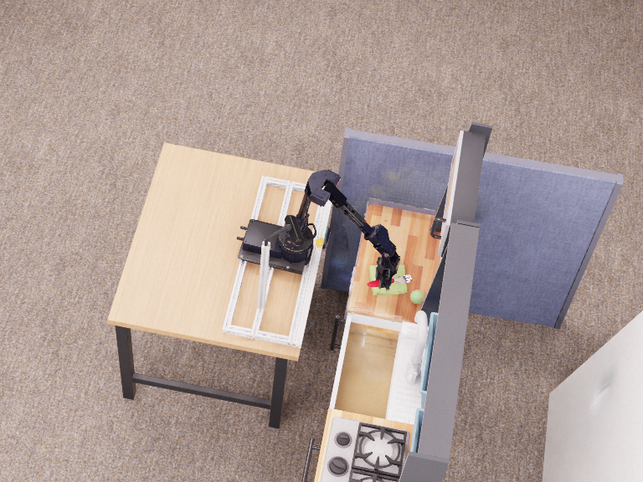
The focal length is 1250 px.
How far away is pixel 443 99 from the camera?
4817 millimetres

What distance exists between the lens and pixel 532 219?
12.650 ft

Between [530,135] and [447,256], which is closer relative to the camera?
[447,256]

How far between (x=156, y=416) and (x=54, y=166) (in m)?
1.063

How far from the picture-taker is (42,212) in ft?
14.359

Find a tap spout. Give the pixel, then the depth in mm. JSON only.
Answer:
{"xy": [422, 327], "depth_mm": 3369}

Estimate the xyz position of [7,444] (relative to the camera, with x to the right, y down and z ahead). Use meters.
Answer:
(-0.973, 0.633, 3.888)

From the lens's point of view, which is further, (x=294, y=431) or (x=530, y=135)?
(x=530, y=135)

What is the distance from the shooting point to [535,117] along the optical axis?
4803 millimetres

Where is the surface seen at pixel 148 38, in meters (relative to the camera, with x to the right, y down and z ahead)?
(-0.672, -0.789, 4.869)

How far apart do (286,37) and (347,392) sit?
6.000ft

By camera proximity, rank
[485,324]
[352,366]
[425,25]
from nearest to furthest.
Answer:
[352,366] → [485,324] → [425,25]

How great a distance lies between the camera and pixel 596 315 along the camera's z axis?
4.328 metres

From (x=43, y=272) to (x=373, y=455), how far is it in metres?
1.469

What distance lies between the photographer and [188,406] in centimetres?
401.1

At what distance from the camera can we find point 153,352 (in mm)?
4107

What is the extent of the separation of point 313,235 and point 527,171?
0.658 m

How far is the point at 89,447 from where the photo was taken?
3905 mm
